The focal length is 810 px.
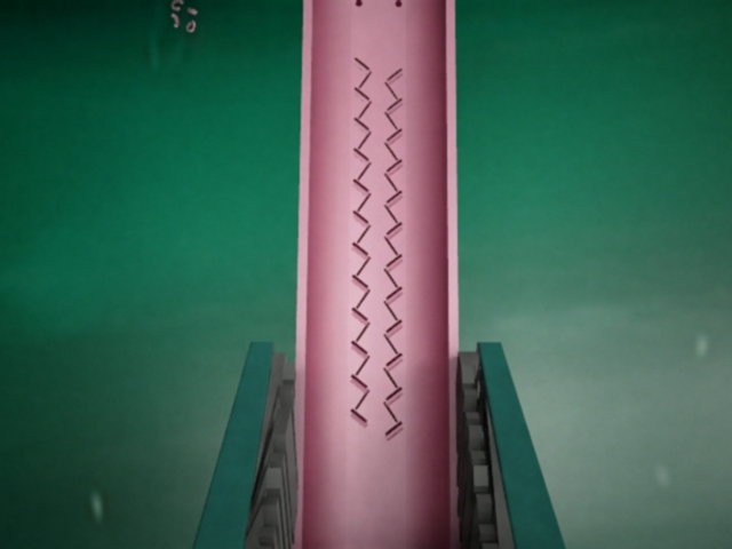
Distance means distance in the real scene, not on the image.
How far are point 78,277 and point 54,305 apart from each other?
0.014m

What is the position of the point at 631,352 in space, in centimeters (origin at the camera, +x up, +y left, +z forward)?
(-2.8, -9.6, 29.1)

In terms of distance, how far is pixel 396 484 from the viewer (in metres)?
0.145

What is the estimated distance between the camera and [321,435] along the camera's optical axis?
0.144 metres

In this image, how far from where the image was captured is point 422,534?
0.467ft

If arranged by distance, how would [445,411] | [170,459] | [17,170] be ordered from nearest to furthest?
[445,411], [170,459], [17,170]

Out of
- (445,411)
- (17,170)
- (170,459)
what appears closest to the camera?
(445,411)

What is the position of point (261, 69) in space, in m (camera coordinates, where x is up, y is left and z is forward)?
(0.081, 0.042, 0.320)

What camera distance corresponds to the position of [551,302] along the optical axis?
0.970 ft

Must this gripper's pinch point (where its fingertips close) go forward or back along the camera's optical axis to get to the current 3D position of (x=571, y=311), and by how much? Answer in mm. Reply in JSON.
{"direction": "forward", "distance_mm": 151}

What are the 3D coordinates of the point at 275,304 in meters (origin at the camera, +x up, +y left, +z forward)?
(-0.011, 0.034, 0.298)

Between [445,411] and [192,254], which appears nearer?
[445,411]

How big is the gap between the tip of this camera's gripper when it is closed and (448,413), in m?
0.013

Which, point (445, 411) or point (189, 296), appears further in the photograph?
point (189, 296)

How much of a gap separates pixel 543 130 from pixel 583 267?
0.055 meters

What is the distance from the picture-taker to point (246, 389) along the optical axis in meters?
0.128

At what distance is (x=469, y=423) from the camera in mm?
124

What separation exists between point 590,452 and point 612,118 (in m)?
0.127

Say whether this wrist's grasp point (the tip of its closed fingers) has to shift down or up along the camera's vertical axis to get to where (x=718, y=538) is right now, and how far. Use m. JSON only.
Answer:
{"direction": "down", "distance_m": 0.068}

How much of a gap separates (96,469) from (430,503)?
180 millimetres

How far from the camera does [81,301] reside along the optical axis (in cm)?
30.0

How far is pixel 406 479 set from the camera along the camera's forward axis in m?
0.145

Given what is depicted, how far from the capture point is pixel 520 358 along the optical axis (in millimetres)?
291

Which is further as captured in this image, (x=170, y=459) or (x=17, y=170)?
(x=17, y=170)

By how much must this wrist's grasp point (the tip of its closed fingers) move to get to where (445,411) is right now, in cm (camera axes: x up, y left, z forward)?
(-0.2, -1.2, -0.1)

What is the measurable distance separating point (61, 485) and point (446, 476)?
7.57 inches
